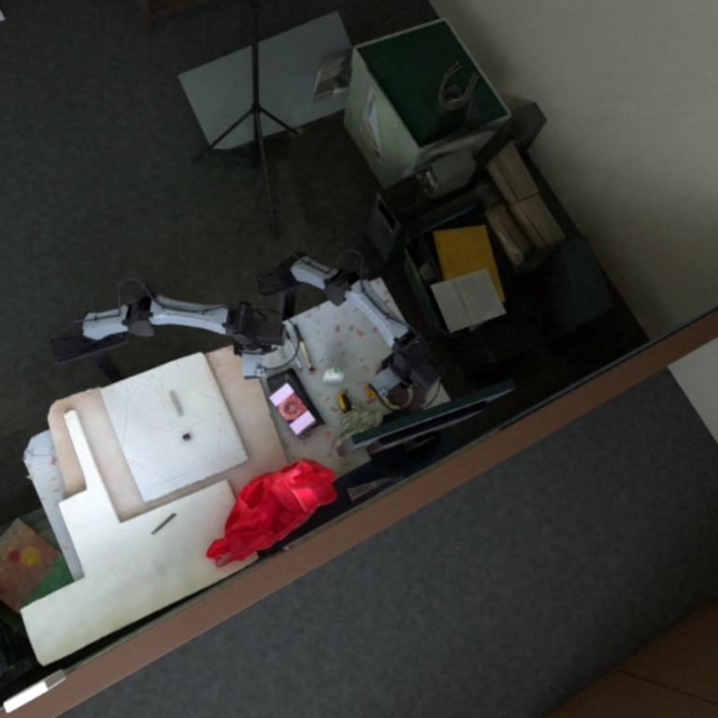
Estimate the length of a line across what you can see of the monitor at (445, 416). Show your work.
Actual span ~ 44.1 cm
Opposite edges: (369, 455), (514, 382)
Span in pixels = sqrt((514 - 369)**2 + (455 - 382)**2) = 162 px
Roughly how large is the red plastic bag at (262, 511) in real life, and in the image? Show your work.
Actual span ~ 37.9 cm
Opposite edges: (205, 554), (324, 465)
Span in pixels = sqrt((324 - 205)**2 + (554 - 465)**2) = 149 px
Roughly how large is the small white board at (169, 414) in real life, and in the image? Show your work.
Actual span ~ 34.4 cm
Opposite edges: (151, 369), (196, 481)
Span in pixels = sqrt((196 - 151)**2 + (481 - 369)**2) = 121 px
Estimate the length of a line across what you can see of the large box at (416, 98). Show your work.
Actual span ~ 61.7 cm
Opposite edges: (352, 138), (476, 62)
Span in pixels = sqrt((476 - 352)**2 + (138 - 62)**2) = 145 px
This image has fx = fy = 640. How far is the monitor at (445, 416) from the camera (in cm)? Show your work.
Distance = focal length * actual span / span in pixels = 640 * 44.1 / 162 = 174.2 cm
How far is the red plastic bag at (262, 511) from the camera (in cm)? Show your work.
Distance = focal length * actual span / span in pixels = 640 * 37.9 / 149 = 162.8 cm
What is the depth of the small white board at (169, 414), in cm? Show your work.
Distance = focal length * actual span / span in pixels = 640 * 34.4 / 121 = 182.0 cm
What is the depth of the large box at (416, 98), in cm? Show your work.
Distance = focal length * actual span / span in pixels = 640 * 61.7 / 145 = 272.3 cm
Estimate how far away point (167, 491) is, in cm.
173.5
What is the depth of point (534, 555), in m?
2.53
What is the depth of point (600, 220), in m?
2.82
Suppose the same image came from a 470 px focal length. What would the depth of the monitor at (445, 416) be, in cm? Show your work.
Distance = focal length * actual span / span in pixels = 470 * 44.1 / 162 = 127.9 cm
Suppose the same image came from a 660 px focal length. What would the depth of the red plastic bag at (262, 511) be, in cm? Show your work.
Distance = focal length * actual span / span in pixels = 660 * 37.9 / 149 = 167.9 cm
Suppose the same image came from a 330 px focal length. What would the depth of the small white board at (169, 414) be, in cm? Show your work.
Distance = focal length * actual span / span in pixels = 330 * 34.4 / 121 = 93.8 cm
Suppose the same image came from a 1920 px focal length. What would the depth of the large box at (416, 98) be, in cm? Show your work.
Distance = focal length * actual span / span in pixels = 1920 * 61.7 / 145 = 817.0 cm
